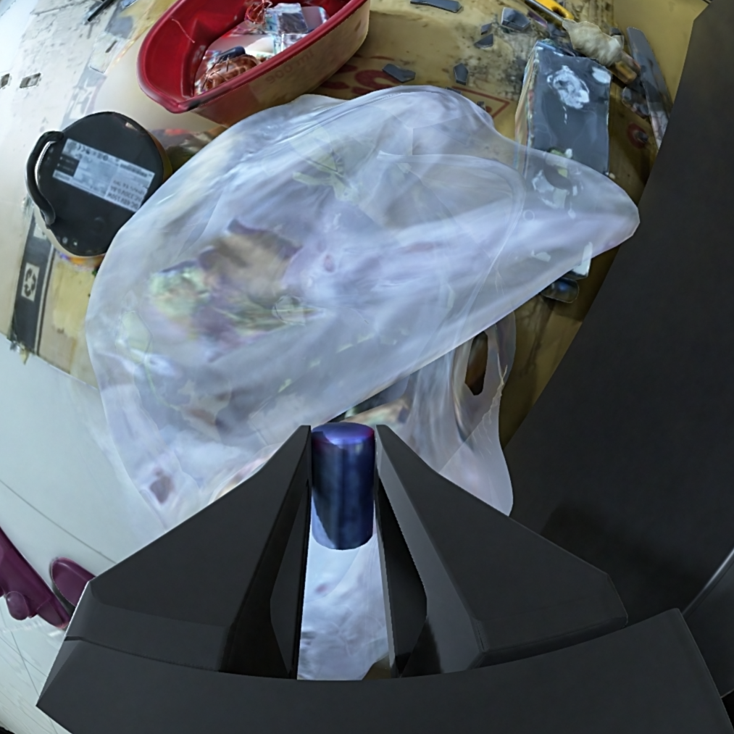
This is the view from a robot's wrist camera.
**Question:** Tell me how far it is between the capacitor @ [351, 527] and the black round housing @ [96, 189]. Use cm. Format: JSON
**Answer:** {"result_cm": 32.1}

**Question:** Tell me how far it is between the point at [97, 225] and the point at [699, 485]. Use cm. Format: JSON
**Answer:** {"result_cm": 40.1}

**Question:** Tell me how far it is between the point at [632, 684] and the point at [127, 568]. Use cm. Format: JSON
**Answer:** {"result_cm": 5.7}

